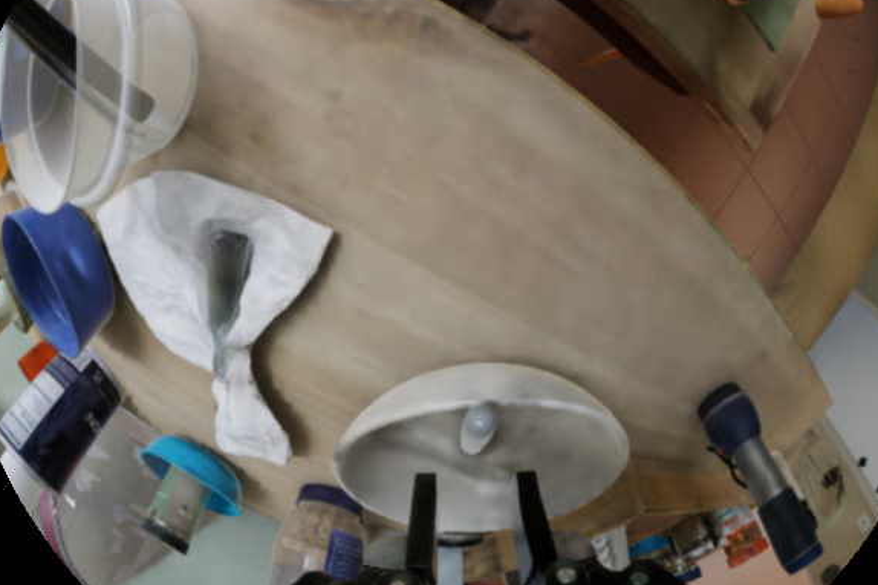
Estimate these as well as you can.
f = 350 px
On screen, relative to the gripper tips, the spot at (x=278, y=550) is lower.
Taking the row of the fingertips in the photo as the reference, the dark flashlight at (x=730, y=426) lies above it.
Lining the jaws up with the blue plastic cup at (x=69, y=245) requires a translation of 23.0 cm left and 8.2 cm up.
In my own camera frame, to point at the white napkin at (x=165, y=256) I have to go up.
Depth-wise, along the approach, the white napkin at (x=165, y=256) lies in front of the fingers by 5.5 cm.
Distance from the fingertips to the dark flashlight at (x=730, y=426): 19.0 cm.
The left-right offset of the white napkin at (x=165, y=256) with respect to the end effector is 16.2 cm left.
